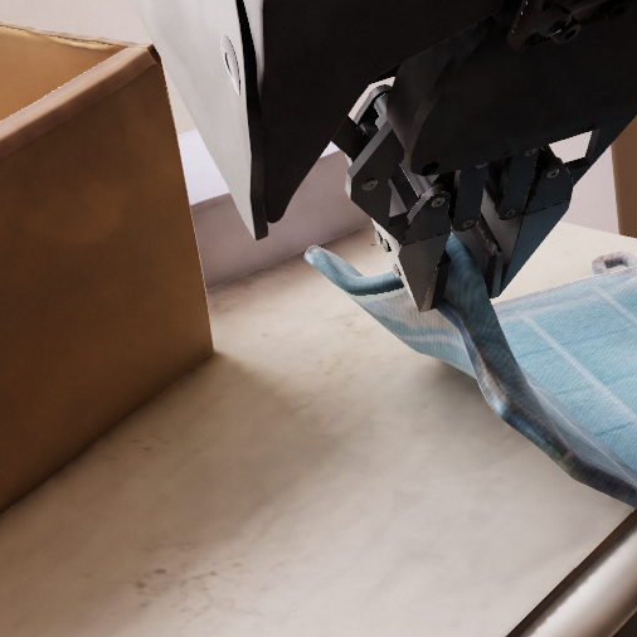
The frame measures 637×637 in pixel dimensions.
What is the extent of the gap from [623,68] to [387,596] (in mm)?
166

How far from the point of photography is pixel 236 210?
70.0 cm

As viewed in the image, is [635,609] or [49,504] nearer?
[635,609]

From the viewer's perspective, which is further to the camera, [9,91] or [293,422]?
[9,91]

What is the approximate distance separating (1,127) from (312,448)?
13.2 centimetres

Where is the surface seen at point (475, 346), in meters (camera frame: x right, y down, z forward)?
(0.041, 0.007, 0.533)

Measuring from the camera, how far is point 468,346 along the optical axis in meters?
0.54

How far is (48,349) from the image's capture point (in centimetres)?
60.4

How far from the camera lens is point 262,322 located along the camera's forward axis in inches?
26.89

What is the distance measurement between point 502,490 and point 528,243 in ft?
0.27

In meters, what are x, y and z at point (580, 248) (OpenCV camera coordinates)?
(0.089, -0.024, 0.697)

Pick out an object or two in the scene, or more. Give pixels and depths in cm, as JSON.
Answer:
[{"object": "blue checked folded cloth", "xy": [602, 380], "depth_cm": 61.0}]

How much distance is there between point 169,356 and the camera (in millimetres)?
651

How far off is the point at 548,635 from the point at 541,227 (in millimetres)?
105

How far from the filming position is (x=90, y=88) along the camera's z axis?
59.4 cm

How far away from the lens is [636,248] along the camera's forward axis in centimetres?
69.2

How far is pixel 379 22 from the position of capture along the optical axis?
0.40 m
